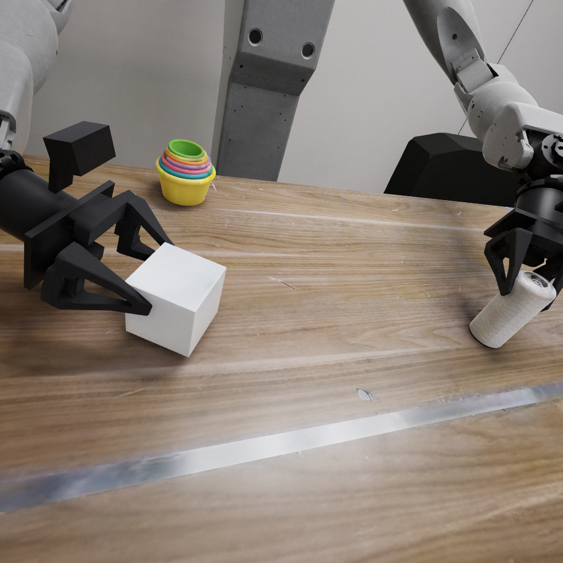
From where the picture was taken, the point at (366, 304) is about four hundred eighty-one millimetres away.
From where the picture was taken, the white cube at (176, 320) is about three hundred nine millimetres away.
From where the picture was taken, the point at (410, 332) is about four hundred sixty-two millimetres away.
